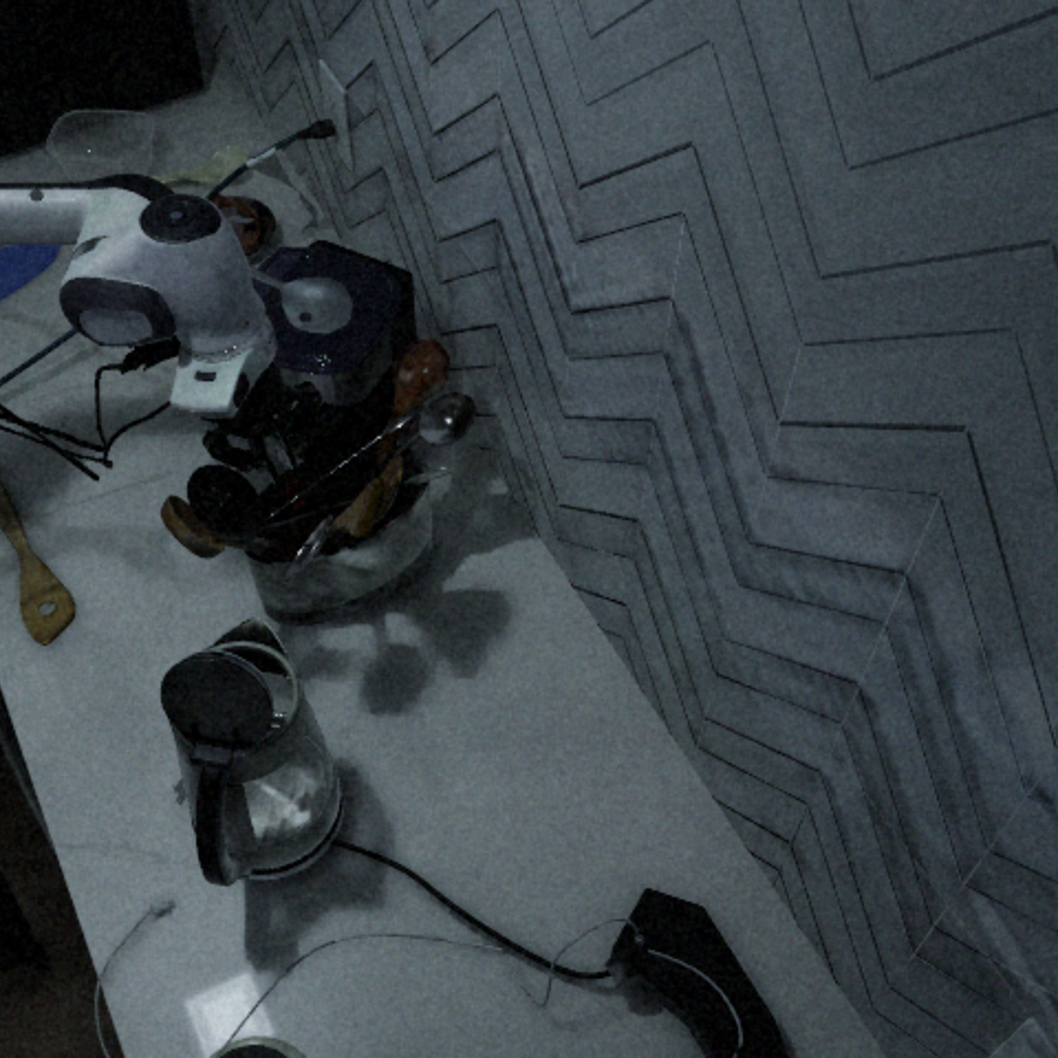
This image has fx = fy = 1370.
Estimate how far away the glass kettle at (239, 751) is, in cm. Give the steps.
Actual size ≈ 13.3 cm
Edge pixels: (181, 773), (317, 724)
Size in pixels = √((317 - 181)² + (773 - 724)²) = 145 px
Distance from the camera = focal length · actual size / size in pixels = 1370 · 13.3 / 145 = 125.7 cm
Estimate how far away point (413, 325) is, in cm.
158.5
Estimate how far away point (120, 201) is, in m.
1.29
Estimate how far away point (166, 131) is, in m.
2.12
